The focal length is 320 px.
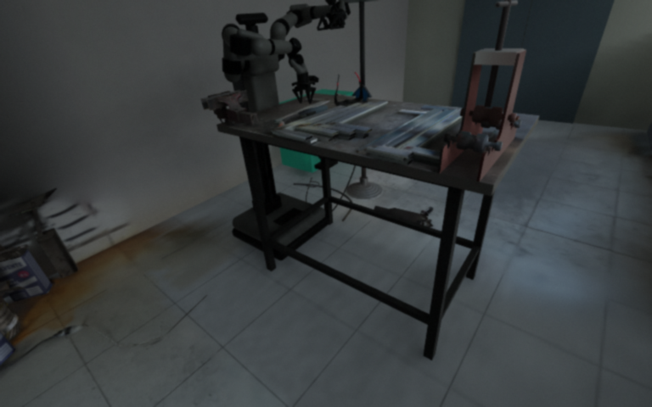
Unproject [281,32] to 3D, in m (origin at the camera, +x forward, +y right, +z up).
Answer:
(1.638, -0.230, 0.883)

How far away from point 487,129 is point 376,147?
1.634 feet

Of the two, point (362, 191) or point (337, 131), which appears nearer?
point (337, 131)

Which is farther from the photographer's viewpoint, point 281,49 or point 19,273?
point 19,273

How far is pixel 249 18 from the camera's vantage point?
1.522 m

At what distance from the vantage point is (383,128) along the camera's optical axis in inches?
51.42

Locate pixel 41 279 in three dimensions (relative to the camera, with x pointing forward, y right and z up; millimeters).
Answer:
(1876, -1684, -449)

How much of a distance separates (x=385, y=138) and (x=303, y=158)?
6.229 ft

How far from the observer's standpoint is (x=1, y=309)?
5.218ft

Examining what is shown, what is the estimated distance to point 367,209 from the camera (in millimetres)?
2061

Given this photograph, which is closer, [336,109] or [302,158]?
[336,109]

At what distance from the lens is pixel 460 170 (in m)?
0.929

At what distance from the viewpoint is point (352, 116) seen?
1.376 m

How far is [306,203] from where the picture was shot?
2.242m

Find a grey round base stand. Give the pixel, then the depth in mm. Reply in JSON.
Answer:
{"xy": [366, 188], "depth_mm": 2666}

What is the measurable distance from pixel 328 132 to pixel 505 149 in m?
0.610

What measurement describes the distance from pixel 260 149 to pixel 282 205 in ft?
1.541

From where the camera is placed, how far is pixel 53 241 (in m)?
1.919
